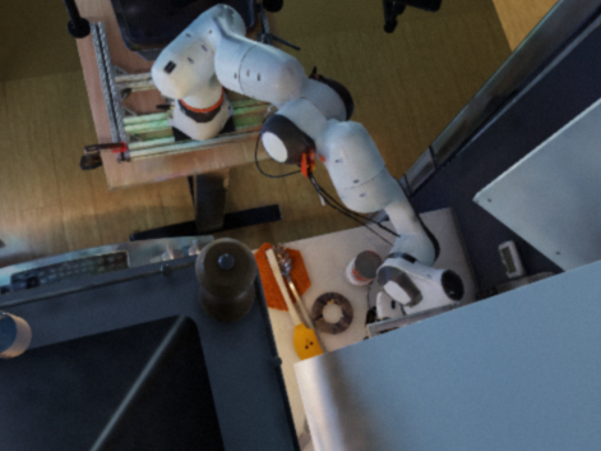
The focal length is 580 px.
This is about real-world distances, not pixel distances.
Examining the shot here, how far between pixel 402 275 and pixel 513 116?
452mm

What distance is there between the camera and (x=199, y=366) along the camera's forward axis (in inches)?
26.32

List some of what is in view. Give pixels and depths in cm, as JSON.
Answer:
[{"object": "yellow spatula", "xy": [304, 340], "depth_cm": 149.5}]

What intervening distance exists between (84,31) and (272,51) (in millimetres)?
776

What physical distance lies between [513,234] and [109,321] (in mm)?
1043

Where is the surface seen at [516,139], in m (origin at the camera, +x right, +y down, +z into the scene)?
(0.491, -0.194, 1.329)

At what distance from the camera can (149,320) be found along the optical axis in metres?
0.689

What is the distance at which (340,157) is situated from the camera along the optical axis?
110.5cm

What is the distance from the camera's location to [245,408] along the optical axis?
678 mm

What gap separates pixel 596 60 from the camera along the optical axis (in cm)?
105.2

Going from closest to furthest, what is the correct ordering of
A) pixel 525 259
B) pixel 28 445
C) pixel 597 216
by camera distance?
pixel 28 445
pixel 597 216
pixel 525 259

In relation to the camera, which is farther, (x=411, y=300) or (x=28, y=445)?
(x=411, y=300)

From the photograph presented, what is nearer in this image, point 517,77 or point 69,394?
point 69,394

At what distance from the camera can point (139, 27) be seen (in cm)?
151.6

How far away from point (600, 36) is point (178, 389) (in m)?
0.933

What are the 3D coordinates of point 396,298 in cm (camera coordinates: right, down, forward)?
(20.8, 15.9, 125.6)

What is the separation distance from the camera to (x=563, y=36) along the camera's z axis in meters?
1.122

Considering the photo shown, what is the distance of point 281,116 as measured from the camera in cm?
111.4
